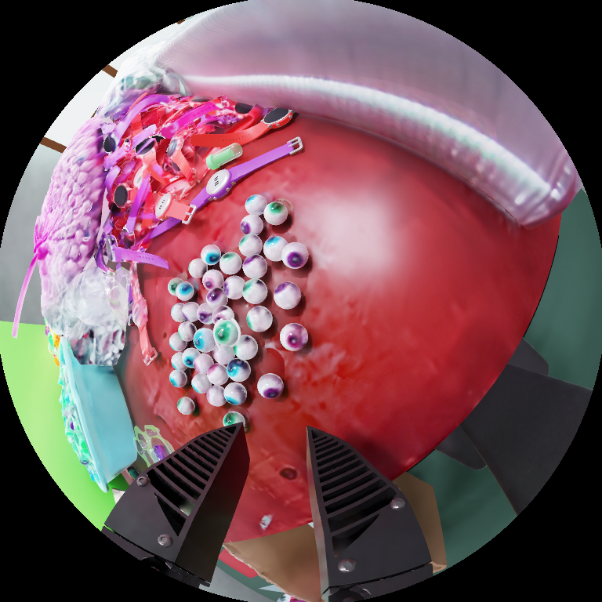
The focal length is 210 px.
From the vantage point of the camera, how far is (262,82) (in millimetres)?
123

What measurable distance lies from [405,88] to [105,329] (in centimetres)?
42.6

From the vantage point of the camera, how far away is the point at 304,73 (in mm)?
95

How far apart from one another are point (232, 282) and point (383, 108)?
0.169m

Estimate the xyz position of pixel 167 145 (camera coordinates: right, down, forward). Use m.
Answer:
(-0.193, -0.225, 0.201)

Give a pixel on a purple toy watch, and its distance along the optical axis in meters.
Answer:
(216, 182), 0.182 meters

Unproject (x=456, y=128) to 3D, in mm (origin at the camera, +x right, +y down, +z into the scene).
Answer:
(89, -99, 67)

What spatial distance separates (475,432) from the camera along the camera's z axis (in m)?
0.243

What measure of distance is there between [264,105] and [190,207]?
157mm

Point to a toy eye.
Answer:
[288,339]

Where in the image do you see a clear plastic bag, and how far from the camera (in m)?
[98, 317], 0.196 m

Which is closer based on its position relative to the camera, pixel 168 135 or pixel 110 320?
pixel 168 135

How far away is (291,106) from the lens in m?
0.152

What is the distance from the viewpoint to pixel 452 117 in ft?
0.207

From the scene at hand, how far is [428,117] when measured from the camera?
0.246 ft

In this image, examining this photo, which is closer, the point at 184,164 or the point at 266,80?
the point at 266,80

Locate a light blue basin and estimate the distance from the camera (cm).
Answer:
[112,426], 19.0 cm

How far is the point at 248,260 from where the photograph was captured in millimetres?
146

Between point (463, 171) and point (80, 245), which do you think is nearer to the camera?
point (463, 171)

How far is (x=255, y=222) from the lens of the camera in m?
0.152
